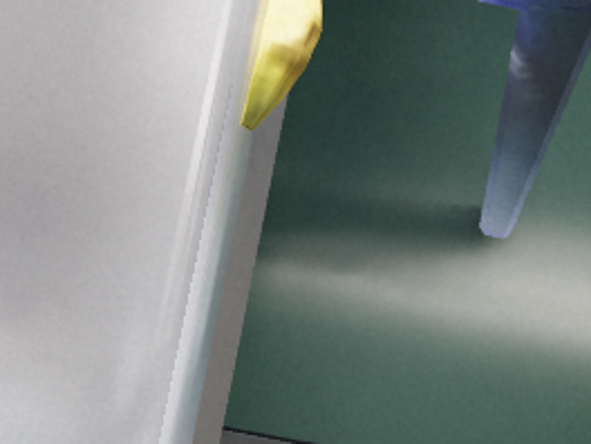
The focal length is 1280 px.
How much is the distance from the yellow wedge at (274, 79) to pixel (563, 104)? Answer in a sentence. Taking depth into account, the yellow wedge at (274, 79) and pixel (563, 104) are 51.4 cm apart.
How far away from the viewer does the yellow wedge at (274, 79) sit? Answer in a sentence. The distance between the lens and the yellow wedge at (274, 79) is 34.8 cm.
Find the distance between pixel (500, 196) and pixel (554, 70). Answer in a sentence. The direct distance between pixel (500, 196) and pixel (554, 70) works out to 24.7 cm.
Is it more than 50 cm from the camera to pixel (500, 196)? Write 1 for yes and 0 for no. 1
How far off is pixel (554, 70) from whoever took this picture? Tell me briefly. Pixel (554, 70) has a depth from the camera of 77.8 cm.
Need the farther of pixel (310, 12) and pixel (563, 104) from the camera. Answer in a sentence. Comparing pixel (310, 12) with pixel (563, 104), the object at greater depth is pixel (563, 104).
